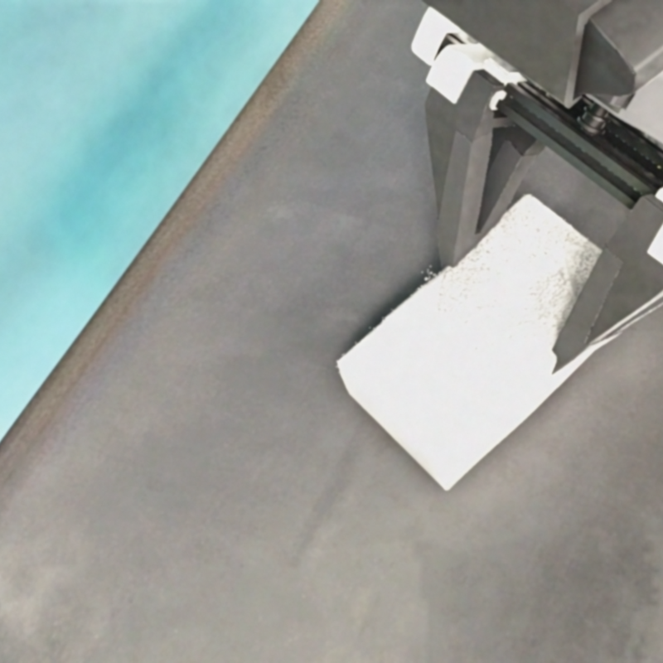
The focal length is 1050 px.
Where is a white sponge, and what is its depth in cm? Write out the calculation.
Position in the image: (466, 321)
Opposite edges: (386, 430), (590, 242)
Size in the image = √((590 - 386)² + (430 - 242)²) = 277 px
Physical size ≈ 10.5 cm
Depth = focal length · physical size / size in the image = 1050 · 10.5 / 277 = 39.8 cm
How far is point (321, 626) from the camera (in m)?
0.374
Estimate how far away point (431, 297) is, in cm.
39.8
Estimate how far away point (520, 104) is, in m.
0.358
